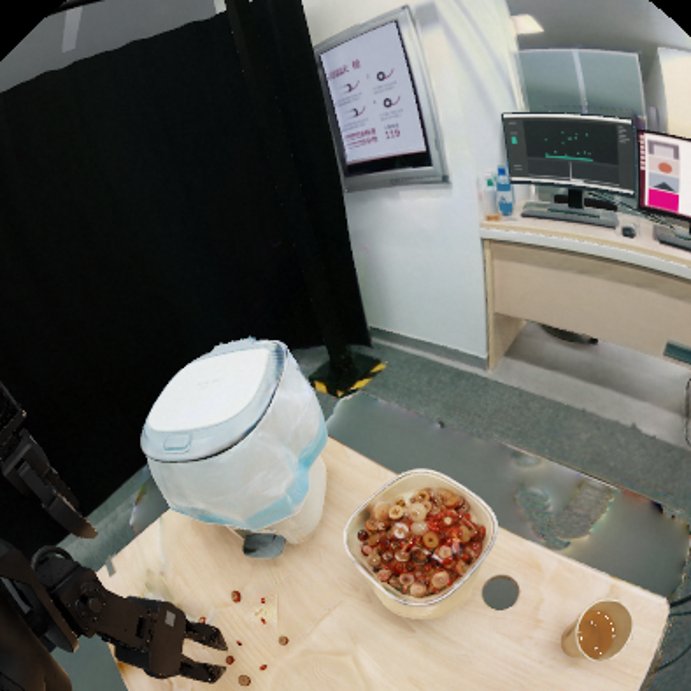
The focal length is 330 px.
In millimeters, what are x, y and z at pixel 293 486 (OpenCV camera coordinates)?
(-61, 160, 349)

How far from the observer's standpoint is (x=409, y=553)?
272mm

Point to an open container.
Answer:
(420, 483)

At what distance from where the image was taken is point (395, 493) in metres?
0.353

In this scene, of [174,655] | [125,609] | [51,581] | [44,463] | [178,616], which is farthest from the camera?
[44,463]

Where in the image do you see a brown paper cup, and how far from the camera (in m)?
(614,634), 0.165 m

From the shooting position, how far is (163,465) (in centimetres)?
31.3

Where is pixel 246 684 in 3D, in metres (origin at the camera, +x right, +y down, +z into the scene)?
(-0.136, 0.428, 0.244)

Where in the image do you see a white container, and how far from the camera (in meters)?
(265,490), 0.328 meters

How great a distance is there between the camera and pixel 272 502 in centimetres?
33.4

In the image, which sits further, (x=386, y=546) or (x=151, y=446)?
(x=151, y=446)

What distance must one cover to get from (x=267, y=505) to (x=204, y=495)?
0.074 m

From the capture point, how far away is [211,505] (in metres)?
0.332

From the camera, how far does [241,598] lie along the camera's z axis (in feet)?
1.192

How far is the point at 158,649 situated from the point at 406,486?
33.0cm

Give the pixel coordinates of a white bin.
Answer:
(213,386)

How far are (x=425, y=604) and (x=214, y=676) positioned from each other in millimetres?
285

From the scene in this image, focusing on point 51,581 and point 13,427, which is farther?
point 13,427

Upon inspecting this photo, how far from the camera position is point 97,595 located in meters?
0.142

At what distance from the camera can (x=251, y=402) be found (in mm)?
334

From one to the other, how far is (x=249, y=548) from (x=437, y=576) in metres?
0.298
